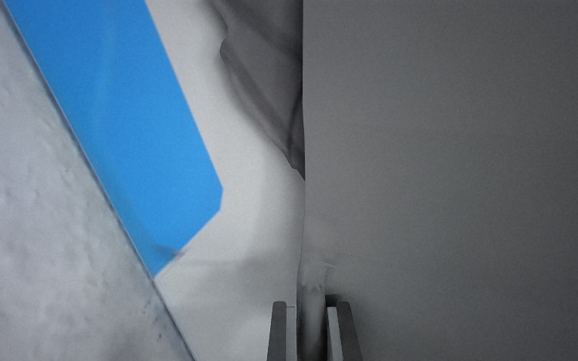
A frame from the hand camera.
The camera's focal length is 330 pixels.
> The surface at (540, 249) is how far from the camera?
8.4 centimeters
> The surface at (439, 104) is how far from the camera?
8.9 centimeters
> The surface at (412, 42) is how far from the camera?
9.0 centimeters
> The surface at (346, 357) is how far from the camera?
9.4 centimeters
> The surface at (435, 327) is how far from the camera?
10.3 centimeters
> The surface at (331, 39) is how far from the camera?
10.1 centimeters
